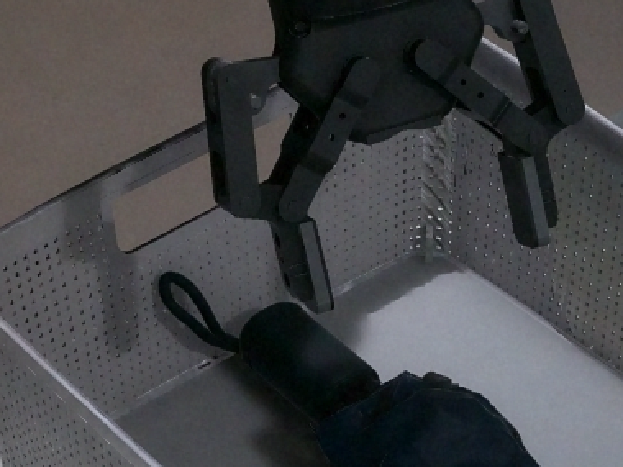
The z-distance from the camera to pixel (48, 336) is one hundred seven centimetres.
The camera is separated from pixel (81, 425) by ninety-seven centimetres.
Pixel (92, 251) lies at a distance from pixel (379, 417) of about fourteen centimetres.
